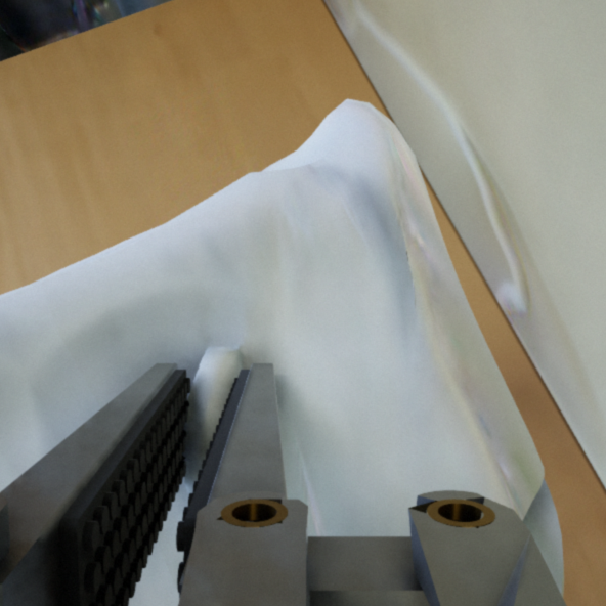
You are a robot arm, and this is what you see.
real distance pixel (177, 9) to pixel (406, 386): 57.3 cm
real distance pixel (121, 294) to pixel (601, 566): 40.0 cm
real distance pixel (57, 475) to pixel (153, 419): 2.9 cm
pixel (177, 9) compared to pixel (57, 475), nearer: Pixel (57, 475)
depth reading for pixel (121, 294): 15.6 cm
